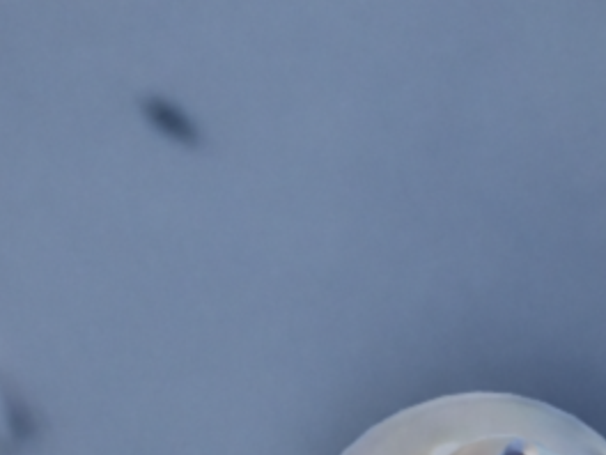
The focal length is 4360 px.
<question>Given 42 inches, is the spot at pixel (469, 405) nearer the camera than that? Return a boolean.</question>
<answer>true</answer>
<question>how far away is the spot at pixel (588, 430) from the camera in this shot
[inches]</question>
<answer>17.5 inches</answer>
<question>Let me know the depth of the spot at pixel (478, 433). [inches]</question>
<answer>17.1 inches</answer>
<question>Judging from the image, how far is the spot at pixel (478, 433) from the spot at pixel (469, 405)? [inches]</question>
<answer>0.2 inches</answer>
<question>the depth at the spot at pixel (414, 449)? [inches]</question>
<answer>17.2 inches</answer>
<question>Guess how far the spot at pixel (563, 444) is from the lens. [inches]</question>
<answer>17.2 inches</answer>
